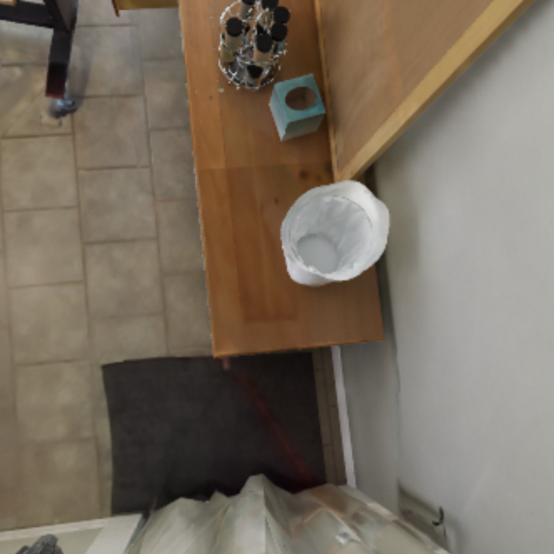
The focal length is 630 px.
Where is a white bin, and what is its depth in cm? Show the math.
Location: (359, 227)
Opposite edges: (282, 243), (388, 221)
Apparent span = sqrt((388 - 282)^2 + (243 - 221)^2) = 108 px
True span: about 25.6 cm
Depth = focal length * true span / apparent span = 630 * 25.6 / 108 = 149.3 cm
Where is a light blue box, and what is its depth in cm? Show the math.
Location: (299, 114)
Opposite edges: (288, 80), (305, 133)
Apparent span = sqrt((305 - 288)^2 + (133 - 80)^2) = 56 px
True span: about 15.1 cm
Depth = focal length * true span / apparent span = 630 * 15.1 / 56 = 169.9 cm
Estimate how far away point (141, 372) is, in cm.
253.9
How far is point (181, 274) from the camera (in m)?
2.603
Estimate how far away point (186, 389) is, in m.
2.552
